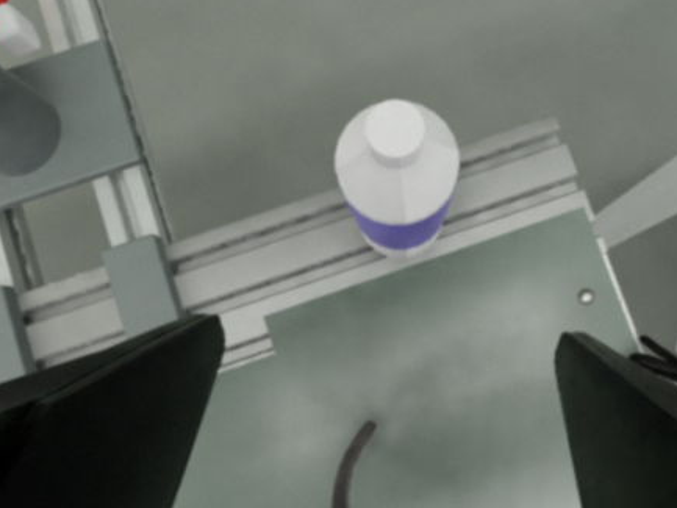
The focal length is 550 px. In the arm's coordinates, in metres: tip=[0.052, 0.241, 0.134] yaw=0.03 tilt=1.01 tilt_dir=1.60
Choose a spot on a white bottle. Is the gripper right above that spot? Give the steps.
White bottle: at (410, 180)
Going straight down, the gripper lands at: (399, 334)
Gap right in the image ~ 0.006 m
Gap up in the image ~ 0.054 m
Image right, in the arm's axes = (cos(yaw), sin(yaw)) = (cos(0.03), sin(0.03)) = (1.000, 0.030)
Image up, in the arm's axes = (-sin(yaw), cos(yaw)) = (-0.030, 1.000)
Move = gap right * image right + gap up * image up = 0.006 * (1.000, 0.030) + 0.054 * (-0.030, 1.000) = (0.004, 0.054) m
Target = tip + move = (0.052, 0.241) + (0.004, 0.054) = (0.056, 0.295) m
Length of the move = sqrt(0.004**2 + 0.054**2) = 0.054 m
Lined up (within 0.02 m)? 0.054 >= 0.02, so no
